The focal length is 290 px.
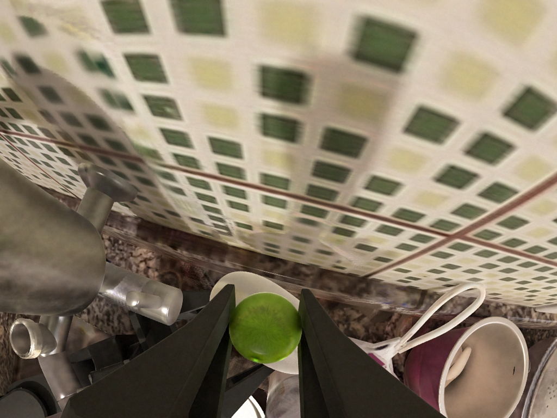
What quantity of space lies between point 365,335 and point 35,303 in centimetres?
32.3

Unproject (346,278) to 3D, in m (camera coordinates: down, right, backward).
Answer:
(0.064, 0.062, -0.249)

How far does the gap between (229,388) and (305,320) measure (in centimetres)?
13.3

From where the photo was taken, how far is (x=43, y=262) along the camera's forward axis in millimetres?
76

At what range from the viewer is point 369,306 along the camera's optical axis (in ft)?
0.988

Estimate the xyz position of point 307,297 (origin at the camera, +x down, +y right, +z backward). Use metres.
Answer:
(0.030, 0.010, -0.094)

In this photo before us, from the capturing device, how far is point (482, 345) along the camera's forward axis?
254 mm

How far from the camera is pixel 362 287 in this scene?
247 millimetres

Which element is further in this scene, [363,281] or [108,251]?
[108,251]

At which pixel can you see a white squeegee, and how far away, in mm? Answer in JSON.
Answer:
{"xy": [384, 351], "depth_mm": 251}

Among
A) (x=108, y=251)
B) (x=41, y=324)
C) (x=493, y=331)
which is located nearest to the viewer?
(x=41, y=324)

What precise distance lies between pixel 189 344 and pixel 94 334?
0.520 m

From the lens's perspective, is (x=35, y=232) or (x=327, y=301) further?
(x=327, y=301)

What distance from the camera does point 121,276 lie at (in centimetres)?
14.1

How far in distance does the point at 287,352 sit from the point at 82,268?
0.297ft

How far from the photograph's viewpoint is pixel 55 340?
126 millimetres

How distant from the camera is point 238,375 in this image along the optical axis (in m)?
0.214

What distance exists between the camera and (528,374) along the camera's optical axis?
0.756ft
